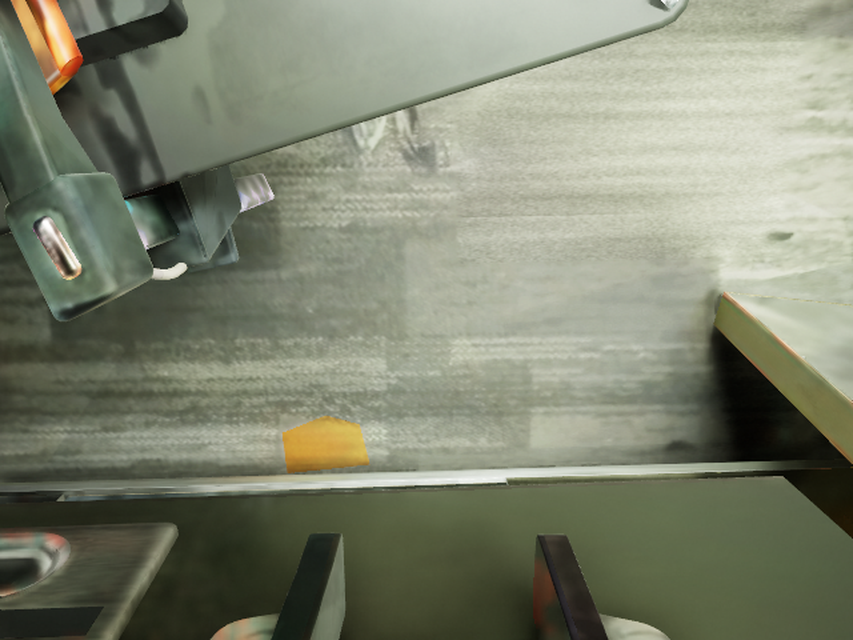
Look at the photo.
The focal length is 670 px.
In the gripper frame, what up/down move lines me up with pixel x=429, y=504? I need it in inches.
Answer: down by 0.4 inches
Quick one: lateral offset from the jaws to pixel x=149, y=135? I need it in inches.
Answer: left by 3.6 inches
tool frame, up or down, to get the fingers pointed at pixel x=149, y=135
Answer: up
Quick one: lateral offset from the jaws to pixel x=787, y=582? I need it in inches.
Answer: right by 3.4 inches
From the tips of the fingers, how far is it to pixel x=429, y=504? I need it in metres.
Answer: around 0.048 metres
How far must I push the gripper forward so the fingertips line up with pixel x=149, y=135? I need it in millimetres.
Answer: around 84 millimetres
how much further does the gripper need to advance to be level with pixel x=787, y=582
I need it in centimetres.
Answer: around 0.7 centimetres
